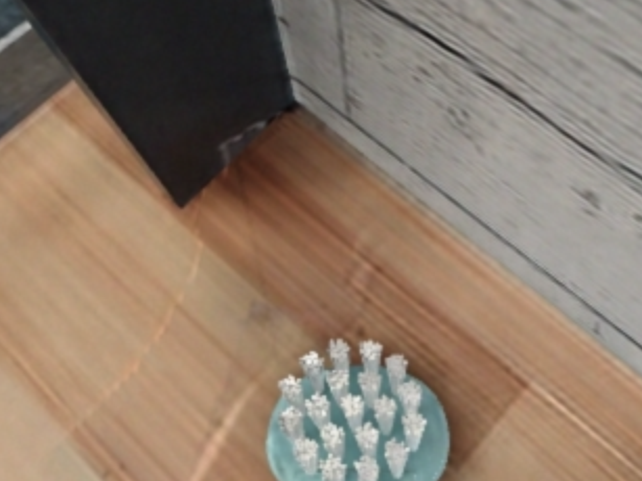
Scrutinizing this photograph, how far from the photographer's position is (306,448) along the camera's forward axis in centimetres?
12.2

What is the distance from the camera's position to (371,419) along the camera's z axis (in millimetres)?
137

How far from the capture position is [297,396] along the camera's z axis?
13.0 cm

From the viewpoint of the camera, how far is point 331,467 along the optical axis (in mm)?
120

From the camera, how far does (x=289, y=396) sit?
12.9 centimetres

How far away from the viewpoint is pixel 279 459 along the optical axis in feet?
0.439

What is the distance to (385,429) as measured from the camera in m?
0.130

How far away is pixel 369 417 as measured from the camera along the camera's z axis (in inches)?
5.41
